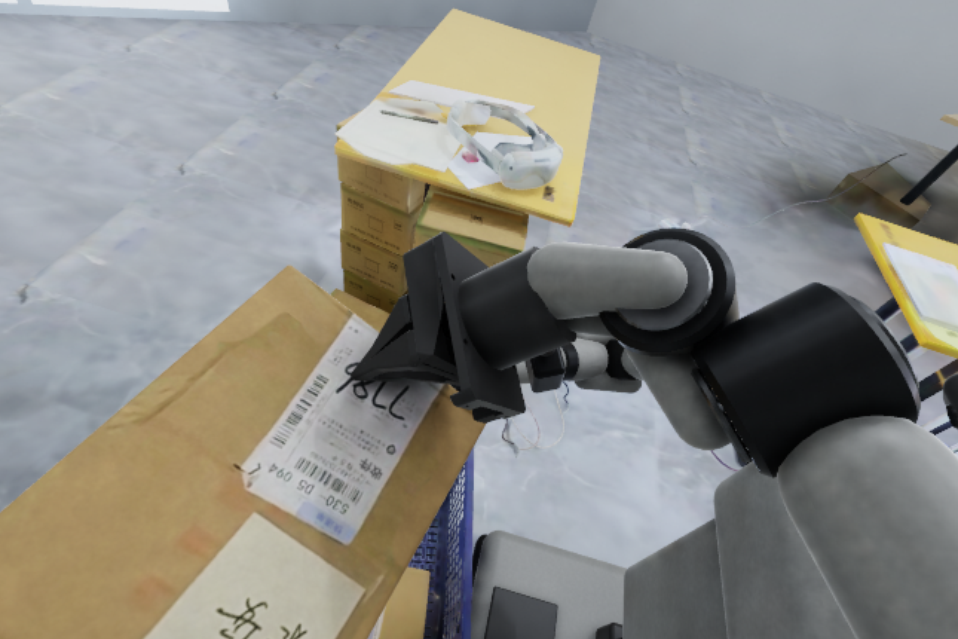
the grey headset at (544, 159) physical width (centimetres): 14.1
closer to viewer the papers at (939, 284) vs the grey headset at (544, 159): grey headset
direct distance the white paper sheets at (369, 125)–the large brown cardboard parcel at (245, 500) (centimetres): 104.1
